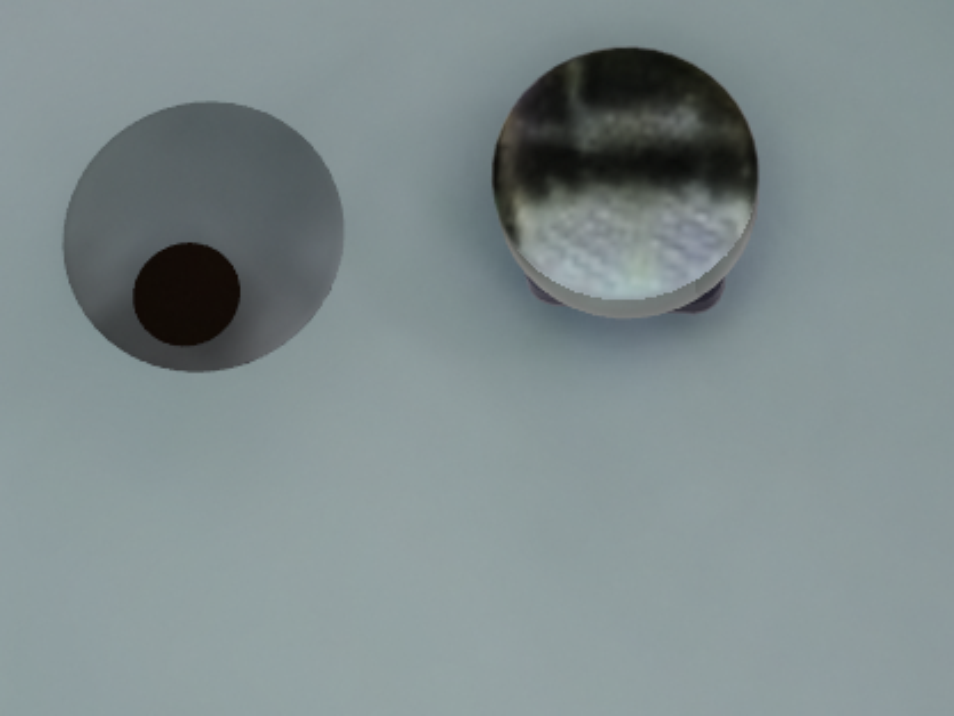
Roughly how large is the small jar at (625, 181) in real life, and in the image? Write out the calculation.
True size ≈ 6.4 cm
Edges: (625, 46), (625, 317)
Size in the image = 317 - 46 = 271 px
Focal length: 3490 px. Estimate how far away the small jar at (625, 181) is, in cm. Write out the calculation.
Depth = focal length · true size / size in the image = 3490 · 6.4 / 271 = 82.4 cm
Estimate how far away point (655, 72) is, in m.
0.811
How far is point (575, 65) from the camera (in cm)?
81.3
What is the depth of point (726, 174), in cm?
80.3
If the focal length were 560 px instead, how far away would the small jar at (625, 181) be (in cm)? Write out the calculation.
Depth = focal length · true size / size in the image = 560 · 6.4 / 271 = 13.2 cm
